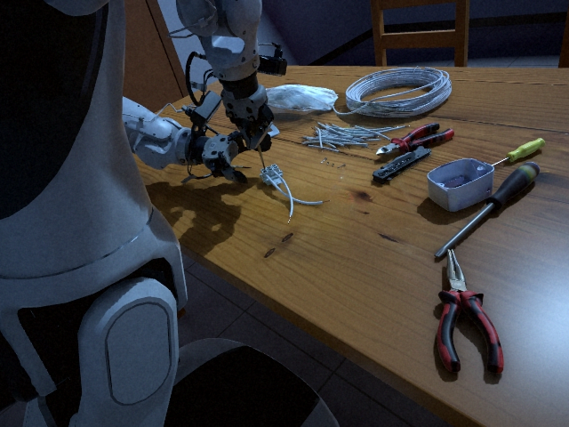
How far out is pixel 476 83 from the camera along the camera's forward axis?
37.92 inches

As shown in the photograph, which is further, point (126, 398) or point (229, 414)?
point (229, 414)

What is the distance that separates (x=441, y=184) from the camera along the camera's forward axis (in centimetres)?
60.9

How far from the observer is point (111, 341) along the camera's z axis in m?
0.485

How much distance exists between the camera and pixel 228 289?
1.677m

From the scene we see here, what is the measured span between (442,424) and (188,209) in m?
0.901

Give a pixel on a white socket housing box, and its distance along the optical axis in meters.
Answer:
(445, 197), 0.597 meters

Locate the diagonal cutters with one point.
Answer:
[398,143]

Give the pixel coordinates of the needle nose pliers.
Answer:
[446, 349]

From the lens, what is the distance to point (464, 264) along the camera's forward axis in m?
0.519

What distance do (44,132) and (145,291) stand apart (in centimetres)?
23.8

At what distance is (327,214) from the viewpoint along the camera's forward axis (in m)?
0.672

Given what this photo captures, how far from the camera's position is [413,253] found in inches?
21.85

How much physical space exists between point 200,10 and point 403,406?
1132mm

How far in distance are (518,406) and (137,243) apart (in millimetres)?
446

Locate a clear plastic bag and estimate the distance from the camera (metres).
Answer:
[290,94], 0.990 metres

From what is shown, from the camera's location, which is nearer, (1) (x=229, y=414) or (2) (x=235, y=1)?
(2) (x=235, y=1)

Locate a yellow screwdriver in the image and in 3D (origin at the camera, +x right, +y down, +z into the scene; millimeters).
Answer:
(533,144), at (418, -116, 670)

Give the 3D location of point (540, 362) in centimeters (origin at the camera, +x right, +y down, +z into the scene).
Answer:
(25.5, 14.8, 39.8)

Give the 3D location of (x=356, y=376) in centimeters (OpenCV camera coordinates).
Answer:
(22.5, 51.6, 123.5)

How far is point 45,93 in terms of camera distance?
346 mm

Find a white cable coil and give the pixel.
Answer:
(389, 80)

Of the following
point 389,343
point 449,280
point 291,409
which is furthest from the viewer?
point 291,409
